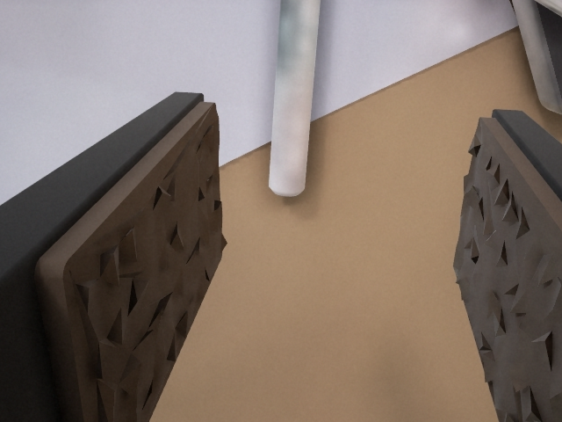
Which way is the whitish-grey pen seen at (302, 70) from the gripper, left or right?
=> Left
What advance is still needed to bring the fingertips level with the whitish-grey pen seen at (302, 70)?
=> 70 millimetres
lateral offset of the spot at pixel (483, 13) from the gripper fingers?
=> Right by 35 millimetres
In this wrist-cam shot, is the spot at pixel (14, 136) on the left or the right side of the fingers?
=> Left
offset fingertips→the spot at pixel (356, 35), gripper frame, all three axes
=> Right by 1 millimetre, up by 11 millimetres, forward by 82 millimetres
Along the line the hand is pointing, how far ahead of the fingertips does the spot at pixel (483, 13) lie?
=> 85 millimetres
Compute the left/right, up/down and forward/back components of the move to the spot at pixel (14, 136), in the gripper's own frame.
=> Left by 94 millimetres, down by 16 millimetres, forward by 71 millimetres
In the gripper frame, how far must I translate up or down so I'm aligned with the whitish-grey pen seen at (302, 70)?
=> Up by 3 millimetres
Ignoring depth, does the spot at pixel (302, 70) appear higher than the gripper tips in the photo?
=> Yes
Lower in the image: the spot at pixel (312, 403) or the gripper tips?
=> The spot at pixel (312, 403)
